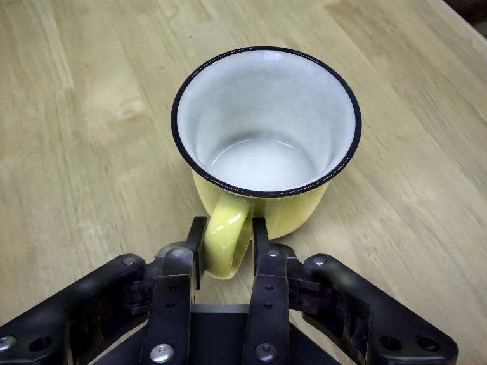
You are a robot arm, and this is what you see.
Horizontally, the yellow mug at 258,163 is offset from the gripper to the right.
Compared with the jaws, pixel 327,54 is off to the right.
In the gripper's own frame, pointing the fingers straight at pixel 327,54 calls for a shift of 9 centimeters right and 10 centimeters up.
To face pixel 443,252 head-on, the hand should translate 14 centimeters right and 3 centimeters down.
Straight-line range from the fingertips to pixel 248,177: 6 centimeters.
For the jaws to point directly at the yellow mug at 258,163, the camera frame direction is up.
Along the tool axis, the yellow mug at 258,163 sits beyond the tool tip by 7 centimeters.
